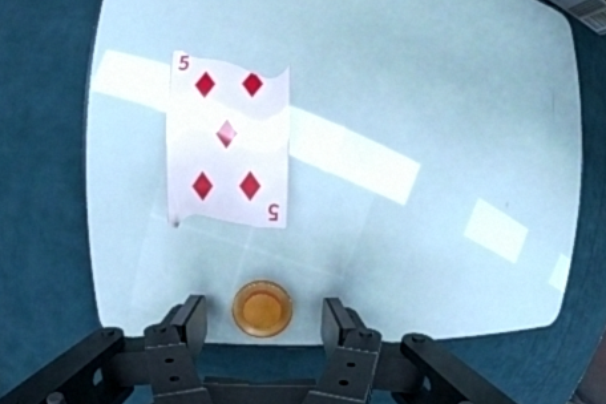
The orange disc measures 3 cm across.
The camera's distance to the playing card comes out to 14 cm.
